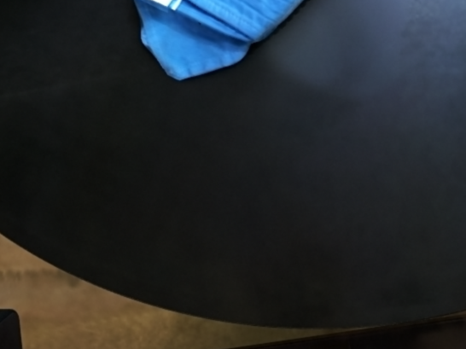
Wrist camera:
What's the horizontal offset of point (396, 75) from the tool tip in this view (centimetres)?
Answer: 11.1 centimetres right, roughly.
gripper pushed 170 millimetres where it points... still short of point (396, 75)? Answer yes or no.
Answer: yes
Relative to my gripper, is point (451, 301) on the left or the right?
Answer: Point (451, 301)? right.
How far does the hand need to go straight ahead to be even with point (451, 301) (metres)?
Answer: Approx. 0.339 metres.
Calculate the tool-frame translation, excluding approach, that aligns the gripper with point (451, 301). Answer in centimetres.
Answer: Shift 15.7 centimetres right and 15.2 centimetres down.
